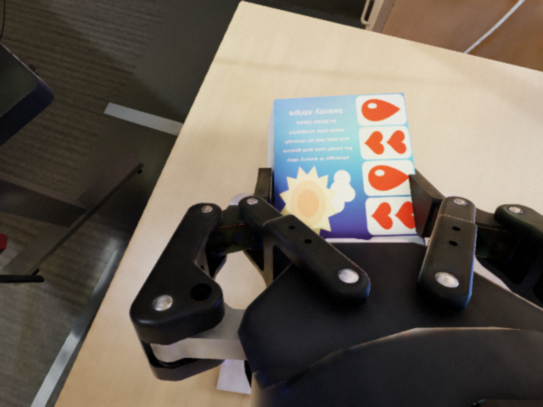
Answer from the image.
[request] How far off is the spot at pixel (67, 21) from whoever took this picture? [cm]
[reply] 125.5
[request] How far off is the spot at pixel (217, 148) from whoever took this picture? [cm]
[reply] 25.3
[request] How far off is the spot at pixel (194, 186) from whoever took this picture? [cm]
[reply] 24.5
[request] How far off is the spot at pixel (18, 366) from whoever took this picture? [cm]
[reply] 89.6
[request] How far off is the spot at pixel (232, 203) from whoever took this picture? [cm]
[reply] 13.0
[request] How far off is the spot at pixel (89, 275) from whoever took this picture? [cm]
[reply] 96.3
